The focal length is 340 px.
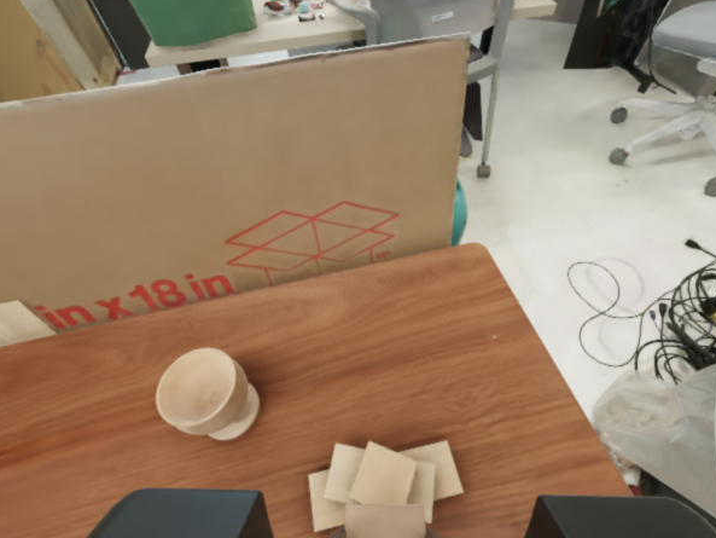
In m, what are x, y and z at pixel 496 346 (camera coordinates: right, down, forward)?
(0.109, 0.061, 0.262)

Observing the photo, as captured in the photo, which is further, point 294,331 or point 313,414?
point 294,331

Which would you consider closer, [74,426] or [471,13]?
[74,426]

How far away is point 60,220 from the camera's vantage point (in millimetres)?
251

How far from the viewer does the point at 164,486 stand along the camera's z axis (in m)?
0.220

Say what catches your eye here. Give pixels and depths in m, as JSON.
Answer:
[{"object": "wooden block", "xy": [393, 486], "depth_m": 0.174}, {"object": "wooden goblet cup", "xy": [192, 408], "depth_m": 0.214}]

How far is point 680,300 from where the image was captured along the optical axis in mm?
1068

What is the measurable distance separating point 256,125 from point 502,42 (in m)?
1.290

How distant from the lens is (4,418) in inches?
9.94

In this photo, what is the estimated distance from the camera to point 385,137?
0.258m

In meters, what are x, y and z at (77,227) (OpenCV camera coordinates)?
(-0.207, -0.030, 0.256)

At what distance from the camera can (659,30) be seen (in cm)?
121.8

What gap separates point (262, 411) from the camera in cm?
24.4

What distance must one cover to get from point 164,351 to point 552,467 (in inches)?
11.63

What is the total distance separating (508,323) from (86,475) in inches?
12.68

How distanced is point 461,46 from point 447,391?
238 millimetres

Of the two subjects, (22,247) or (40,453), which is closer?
(40,453)

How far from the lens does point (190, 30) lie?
3.382 ft
